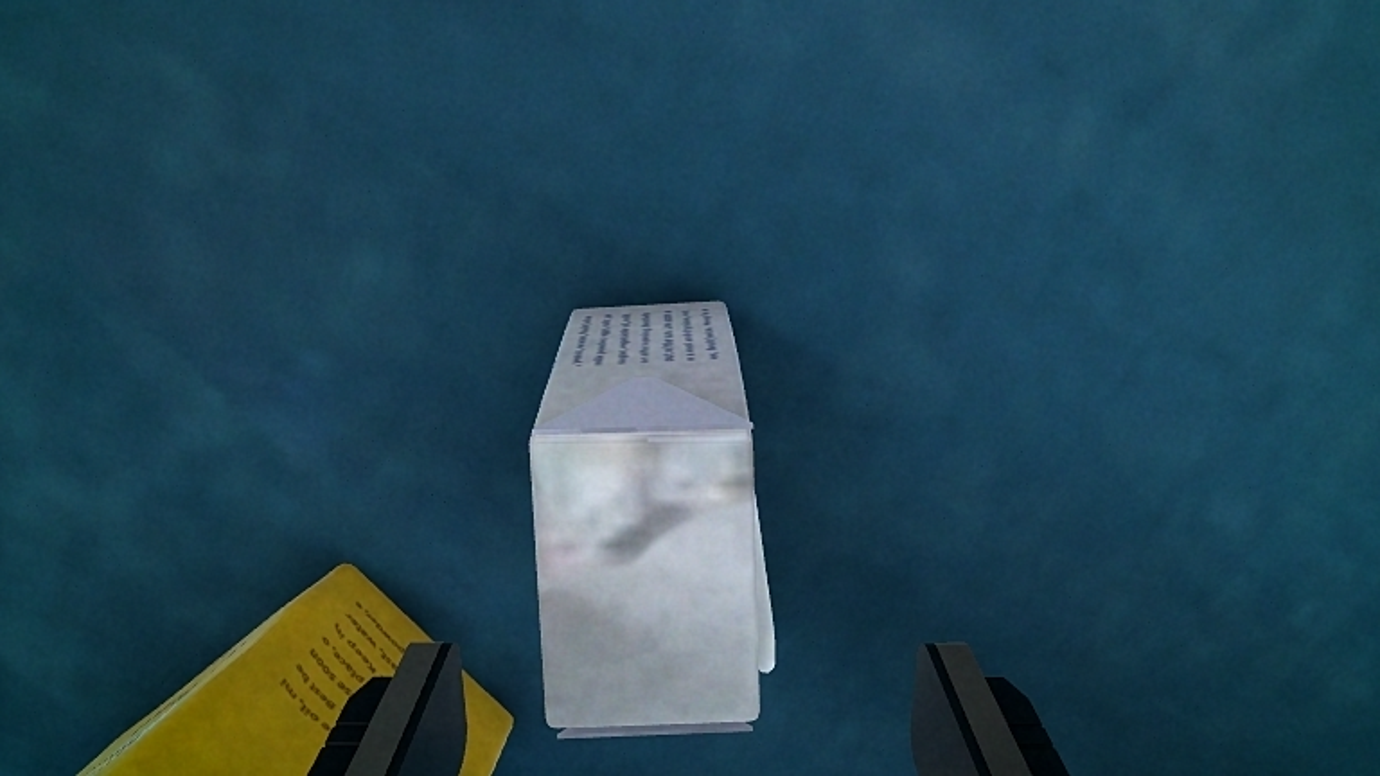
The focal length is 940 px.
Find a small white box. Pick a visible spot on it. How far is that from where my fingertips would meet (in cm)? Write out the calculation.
Where the fingertips would meet: at (688, 684), depth ≈ 15.1 cm
Small white box: at (687, 606), depth ≈ 17.7 cm
Forward = object depth - fingertip depth = 17.7 - 15.1 = 2.6 cm
Right of the fingertips ≈ 0.0 cm
Down from the fingertips ≈ -0.7 cm
Distance = √(forward² + right² + down²) = √(2.6² + 0.0² + (-0.7)²) = 2.7 cm
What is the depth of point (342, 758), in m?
0.125
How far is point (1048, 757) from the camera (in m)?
0.125
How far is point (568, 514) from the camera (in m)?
0.170
